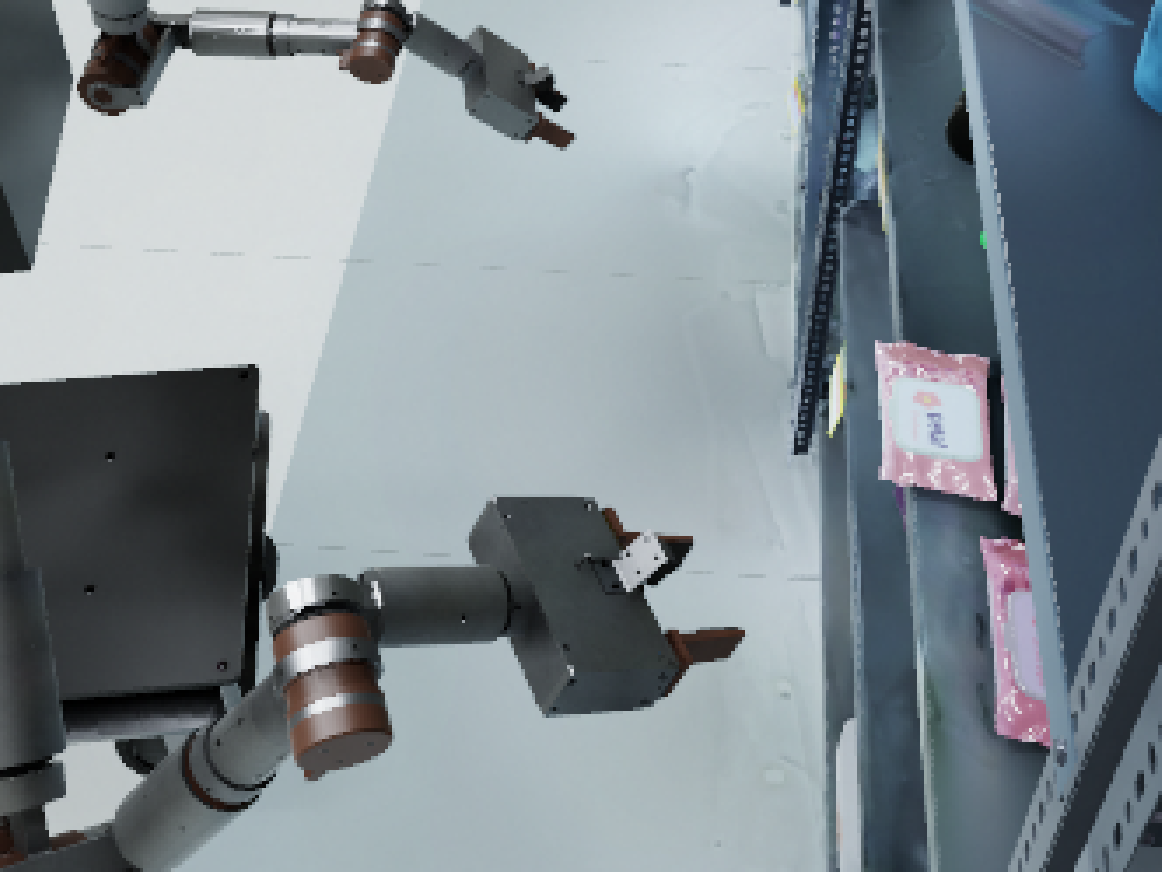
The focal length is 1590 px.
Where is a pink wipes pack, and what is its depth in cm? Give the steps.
Pixel: (950, 457)
Opposite edges: (882, 423), (986, 417)
Size in the image = √((986 − 882)² + (423 − 417)²) = 104 px
Real size ≈ 8.2 cm
Distance = focal length × real size ÷ size in the image = 1590 × 8.2 ÷ 104 = 125.4 cm
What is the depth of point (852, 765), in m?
1.821
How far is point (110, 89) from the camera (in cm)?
187.2
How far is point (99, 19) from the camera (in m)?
1.857
